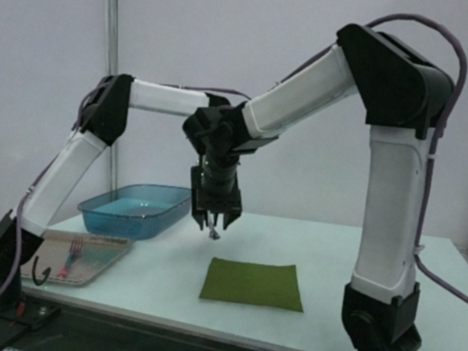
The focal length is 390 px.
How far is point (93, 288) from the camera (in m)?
0.770
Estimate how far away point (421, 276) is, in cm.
87.0
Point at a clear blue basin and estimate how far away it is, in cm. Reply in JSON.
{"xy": [125, 216], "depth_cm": 99.3}
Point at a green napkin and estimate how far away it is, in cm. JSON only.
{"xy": [241, 279], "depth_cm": 82.5}
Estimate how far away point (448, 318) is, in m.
0.696
